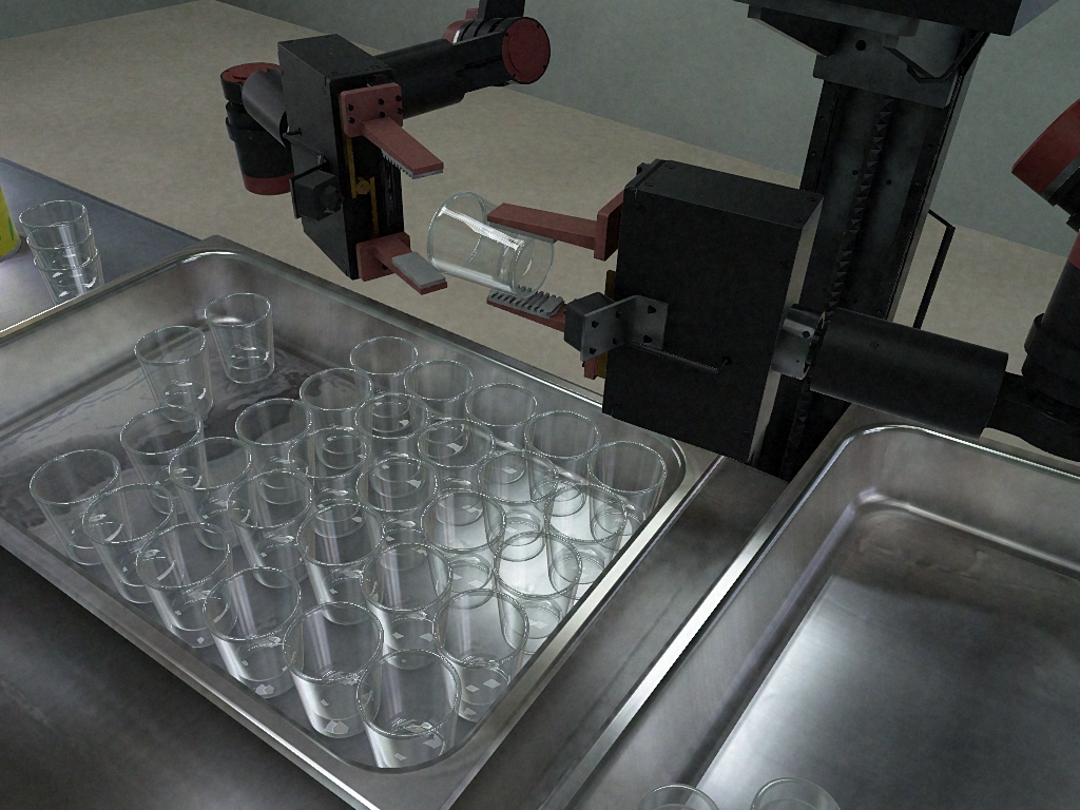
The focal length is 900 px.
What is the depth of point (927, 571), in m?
0.596
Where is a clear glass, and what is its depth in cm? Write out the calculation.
Location: (475, 247)
Edges: (430, 224), (552, 262)
Size in pixels = √((552 - 430)² + (262 - 224)²) = 128 px
Actual size ≈ 7.3 cm
Depth = focal length · actual size / size in pixels = 900 · 7.3 / 128 = 51.3 cm
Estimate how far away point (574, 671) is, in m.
0.533
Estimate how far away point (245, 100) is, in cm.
70.2
